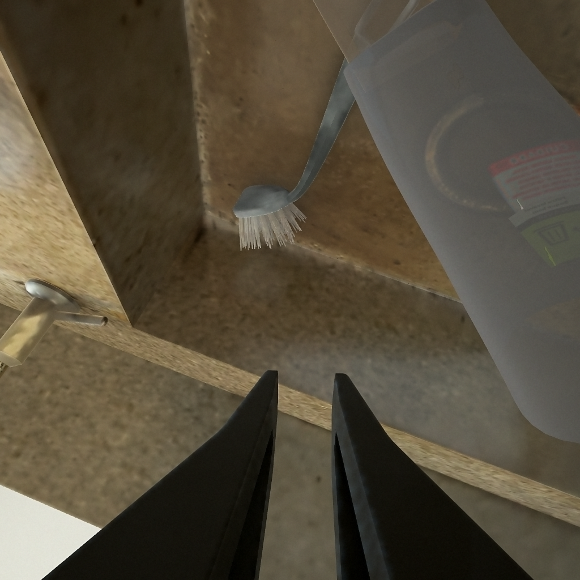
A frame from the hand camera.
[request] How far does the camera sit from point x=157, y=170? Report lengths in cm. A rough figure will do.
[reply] approx. 32 cm
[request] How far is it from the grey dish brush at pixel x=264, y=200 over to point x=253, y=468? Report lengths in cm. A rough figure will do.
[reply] approx. 30 cm
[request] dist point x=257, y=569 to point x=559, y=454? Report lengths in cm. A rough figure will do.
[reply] approx. 35 cm
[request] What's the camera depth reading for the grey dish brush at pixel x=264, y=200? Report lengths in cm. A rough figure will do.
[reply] approx. 36 cm
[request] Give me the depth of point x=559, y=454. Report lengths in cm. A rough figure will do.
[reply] approx. 35 cm
